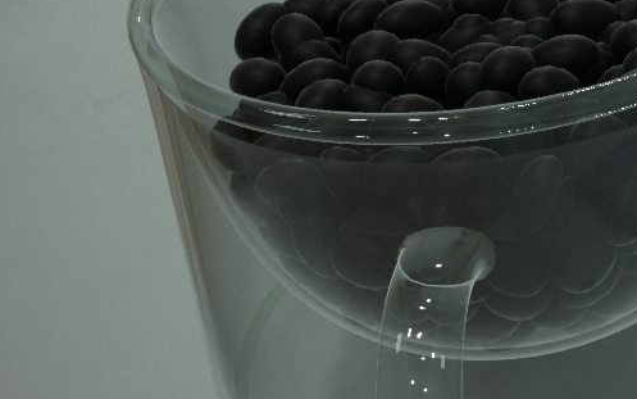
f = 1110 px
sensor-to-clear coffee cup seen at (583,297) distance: 0.119 meters
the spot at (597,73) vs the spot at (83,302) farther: the spot at (83,302)
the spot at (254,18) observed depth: 0.167 meters
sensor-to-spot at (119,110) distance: 0.282 meters
